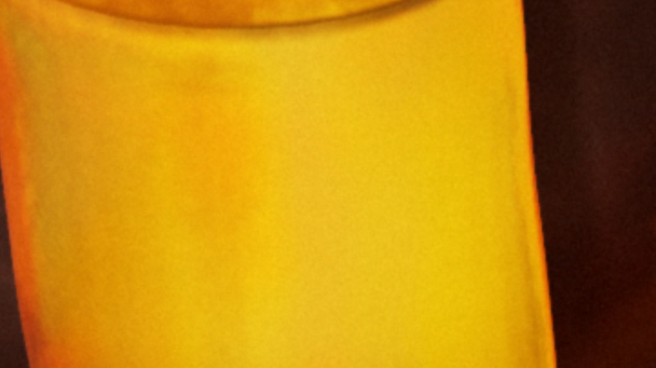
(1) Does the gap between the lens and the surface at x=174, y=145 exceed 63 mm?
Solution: Yep.
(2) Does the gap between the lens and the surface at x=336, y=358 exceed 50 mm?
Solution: Yep.
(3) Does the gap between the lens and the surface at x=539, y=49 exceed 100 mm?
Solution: Yep.
